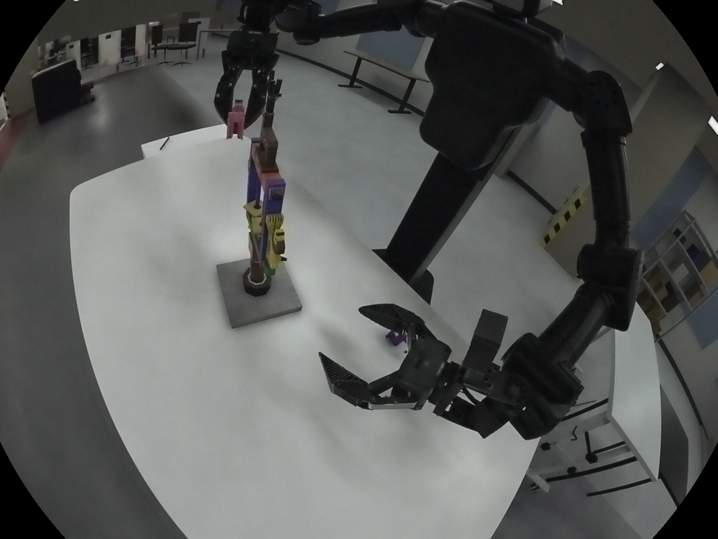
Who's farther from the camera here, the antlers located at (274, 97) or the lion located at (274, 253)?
lion

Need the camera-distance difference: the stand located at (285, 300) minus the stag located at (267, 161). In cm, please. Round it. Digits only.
19

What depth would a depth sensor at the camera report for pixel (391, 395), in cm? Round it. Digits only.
32

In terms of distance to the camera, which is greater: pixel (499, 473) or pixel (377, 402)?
pixel (499, 473)

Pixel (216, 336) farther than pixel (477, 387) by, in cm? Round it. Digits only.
13

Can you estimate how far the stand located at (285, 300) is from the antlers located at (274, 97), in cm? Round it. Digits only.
32

